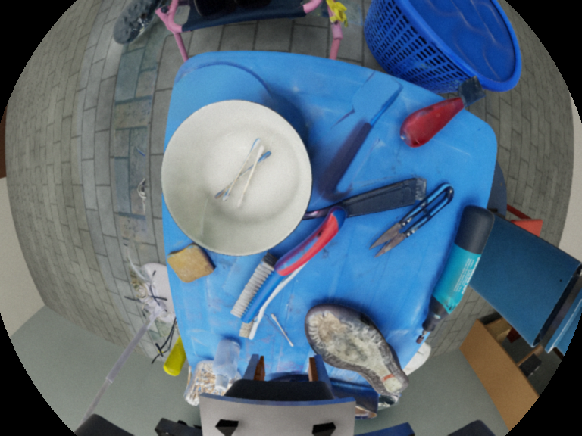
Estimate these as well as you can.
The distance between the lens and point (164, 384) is 89 centimeters.
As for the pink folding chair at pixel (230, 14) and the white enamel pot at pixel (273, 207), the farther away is the pink folding chair.
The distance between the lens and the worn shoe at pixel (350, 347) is 21 centimeters.
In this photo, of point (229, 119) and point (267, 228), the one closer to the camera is point (229, 119).
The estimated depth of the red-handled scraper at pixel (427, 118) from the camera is 15 centimeters.
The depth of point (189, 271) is 22 centimeters.
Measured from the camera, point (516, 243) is 21 centimeters away.
